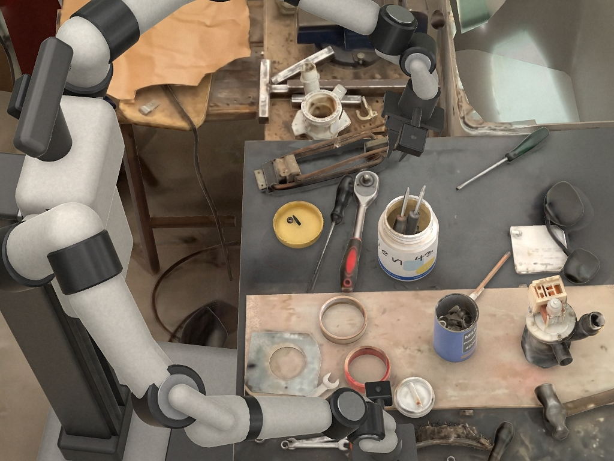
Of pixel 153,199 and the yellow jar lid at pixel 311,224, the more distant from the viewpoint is pixel 153,199.
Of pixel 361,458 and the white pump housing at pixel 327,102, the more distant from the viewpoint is the white pump housing at pixel 327,102.
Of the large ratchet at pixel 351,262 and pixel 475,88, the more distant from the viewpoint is pixel 475,88.
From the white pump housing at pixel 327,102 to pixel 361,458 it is 2.6 ft.
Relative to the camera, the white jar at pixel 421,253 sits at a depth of 7.6 ft.
